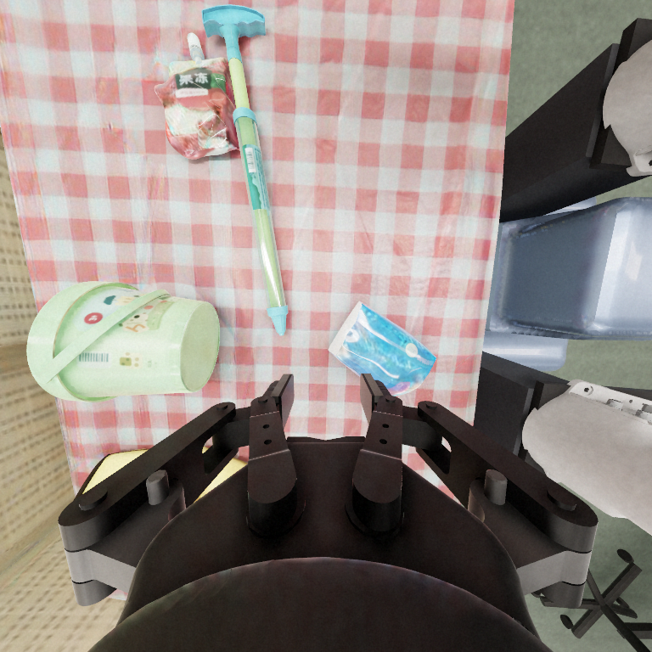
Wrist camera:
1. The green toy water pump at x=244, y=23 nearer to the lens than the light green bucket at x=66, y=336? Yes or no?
no
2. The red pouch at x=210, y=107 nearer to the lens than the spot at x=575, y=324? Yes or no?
yes
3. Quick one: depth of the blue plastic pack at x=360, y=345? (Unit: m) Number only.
0.270
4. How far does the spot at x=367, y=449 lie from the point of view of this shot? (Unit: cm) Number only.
6.5
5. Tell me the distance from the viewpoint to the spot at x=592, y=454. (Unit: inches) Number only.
10.8
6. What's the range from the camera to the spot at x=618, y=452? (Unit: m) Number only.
0.258
